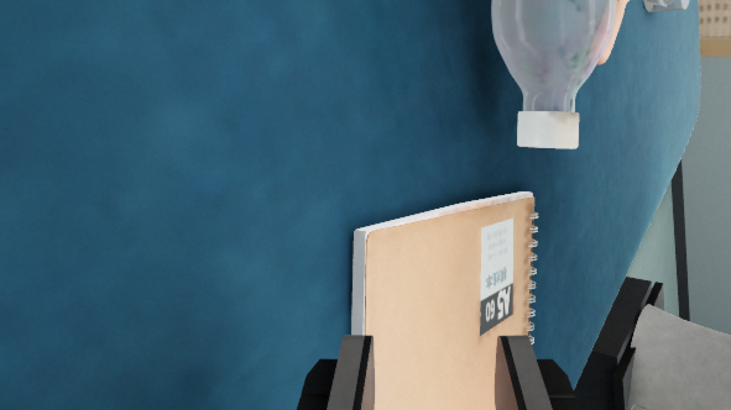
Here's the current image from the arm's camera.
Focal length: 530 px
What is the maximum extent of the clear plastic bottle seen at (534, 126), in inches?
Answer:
1.2 inches
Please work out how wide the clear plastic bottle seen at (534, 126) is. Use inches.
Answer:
0.7 inches
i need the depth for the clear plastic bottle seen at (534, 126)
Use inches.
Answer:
10.3 inches
